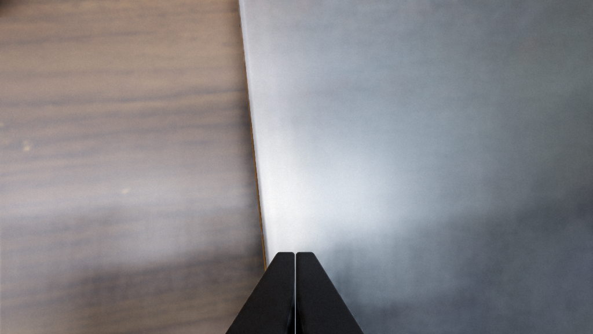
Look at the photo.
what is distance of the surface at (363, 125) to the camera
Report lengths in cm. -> 12.2 centimetres.
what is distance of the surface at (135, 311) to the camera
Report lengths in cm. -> 12.8 centimetres.
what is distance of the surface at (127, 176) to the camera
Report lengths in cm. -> 12.7 centimetres.
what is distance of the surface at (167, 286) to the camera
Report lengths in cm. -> 12.9 centimetres.
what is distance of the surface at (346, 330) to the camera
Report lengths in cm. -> 6.1 centimetres.
